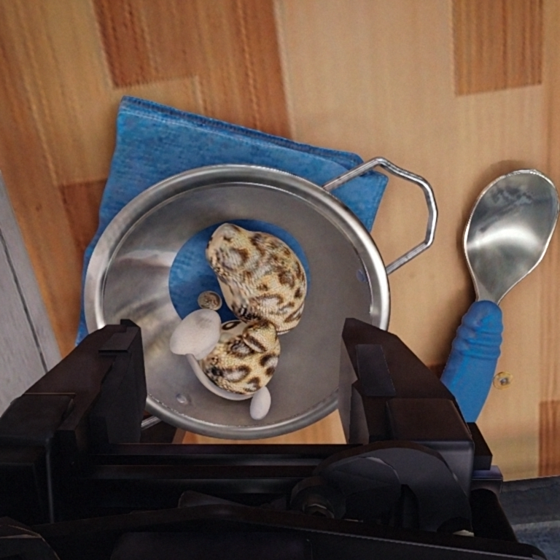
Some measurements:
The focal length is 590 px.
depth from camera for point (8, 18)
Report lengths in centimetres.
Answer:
19.5 centimeters
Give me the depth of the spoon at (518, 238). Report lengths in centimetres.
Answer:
22.1 centimeters
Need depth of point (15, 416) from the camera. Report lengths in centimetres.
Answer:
10.3 centimeters
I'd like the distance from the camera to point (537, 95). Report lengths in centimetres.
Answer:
20.4 centimeters
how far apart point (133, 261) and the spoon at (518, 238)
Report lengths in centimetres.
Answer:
14.2 centimeters
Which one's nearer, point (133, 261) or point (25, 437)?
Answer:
point (25, 437)
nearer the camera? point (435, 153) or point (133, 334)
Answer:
point (133, 334)
